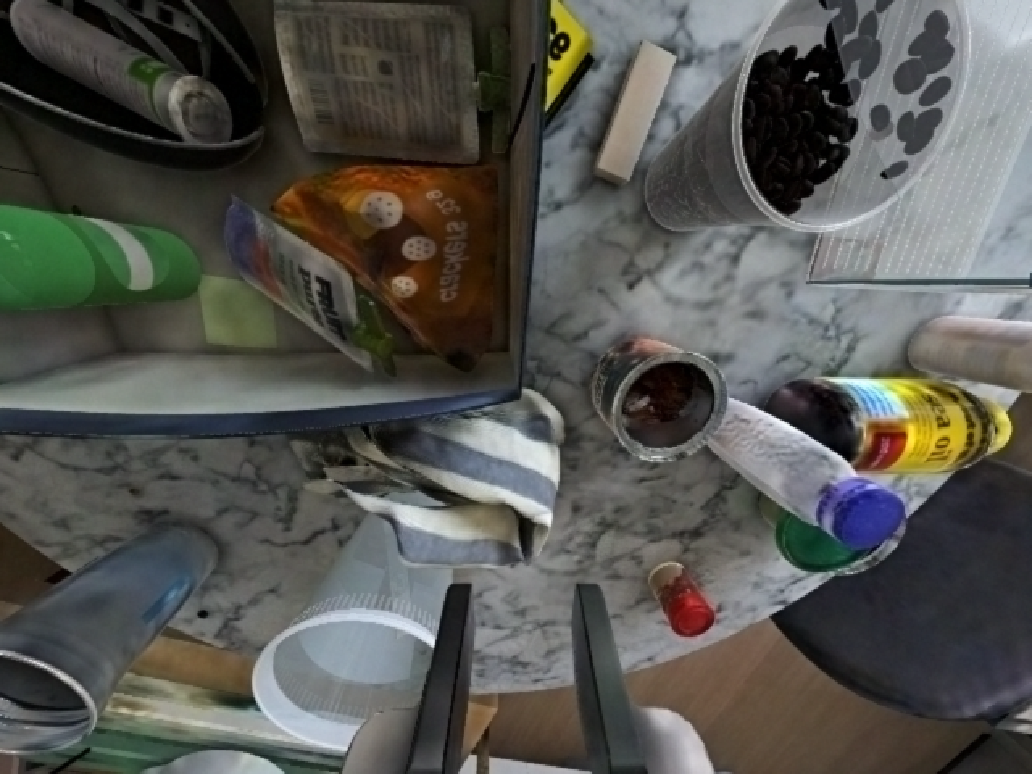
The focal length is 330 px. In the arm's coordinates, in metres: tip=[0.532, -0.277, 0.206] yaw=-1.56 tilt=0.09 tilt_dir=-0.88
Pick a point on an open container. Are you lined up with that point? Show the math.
Open container: at (690, 439)
Where the gripper would land: (502, 401)
Offset right in the image ≈ 0.143 m
Offset up in the image ≈ -0.026 m
Image right, in the arm's axes = (cos(yaw), sin(yaw)) = (cos(-1.56), sin(-1.56)) = (0.011, -1.000)
Image up, in the arm's axes = (-sin(yaw), cos(yaw)) = (1.000, 0.011)
Move = offset right × image right + offset up × image up = 0.143 × (0.011, -1.000) + (-0.026) × (1.000, 0.011) = (-0.024, -0.143) m
Goal = tip + move = (0.532, -0.277) + (-0.024, -0.143) = (0.508, -0.420) m
Distance to move = √((-0.024)² + (-0.143)²) = 0.145 m
Lined up (within 0.02 m)? 0.145 ≥ 0.02, so no
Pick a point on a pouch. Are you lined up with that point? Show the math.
Pouch: at (363, 60)
Where the gripper would land: (502, 401)
Offset right in the image ≈ -0.076 m
Offset up in the image ≈ 0.210 m
Image right, in the arm's axes = (cos(yaw), sin(yaw)) = (cos(-1.56), sin(-1.56)) = (0.011, -1.000)
Image up, in the arm's axes = (-sin(yaw), cos(yaw)) = (1.000, 0.011)
Move = offset right × image right + offset up × image up = -0.076 × (0.011, -1.000) + 0.210 × (1.000, 0.011) = (0.209, 0.078) m
Goal = tip + move = (0.532, -0.277) + (0.209, 0.078) = (0.741, -0.199) m
Distance to move = √(0.209² + 0.078²) = 0.223 m
Lined up (within 0.02 m)? 0.223 ≥ 0.02, so no
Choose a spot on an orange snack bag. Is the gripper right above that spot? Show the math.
Orange snack bag: at (428, 252)
Where the gripper would land: (502, 401)
Offset right in the image ≈ -0.042 m
Offset up in the image ≈ 0.105 m
Image right, in the arm's axes = (cos(yaw), sin(yaw)) = (cos(-1.56), sin(-1.56)) = (0.011, -1.000)
Image up, in the arm's axes = (-sin(yaw), cos(yaw)) = (1.000, 0.011)
Move = offset right × image right + offset up × image up = -0.042 × (0.011, -1.000) + 0.105 × (1.000, 0.011) = (0.105, 0.043) m
Goal = tip + move = (0.532, -0.277) + (0.105, 0.043) = (0.637, -0.234) m
Distance to move = √(0.105² + 0.043²) = 0.113 m
Lined up (within 0.02 m)? 0.113 ≥ 0.02, so no
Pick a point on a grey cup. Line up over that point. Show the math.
Grey cup: at (95, 607)
Where the gripper would land: (502, 401)
Offset right in the image ≈ -0.285 m
Offset up in the image ≈ -0.124 m
Image right, in the arm's axes = (cos(yaw), sin(yaw)) = (cos(-1.56), sin(-1.56)) = (0.011, -1.000)
Image up, in the arm's axes = (-sin(yaw), cos(yaw)) = (1.000, 0.011)
Move = offset right × image right + offset up × image up = -0.285 × (0.011, -1.000) + (-0.124) × (1.000, 0.011) = (-0.127, 0.284) m
Goal = tip + move = (0.532, -0.277) + (-0.127, 0.284) = (0.405, 0.007) m
Distance to move = √((-0.127)² + 0.284²) = 0.311 m
Already lined up (within 0.02 m)? 0.311 ≥ 0.02, so no
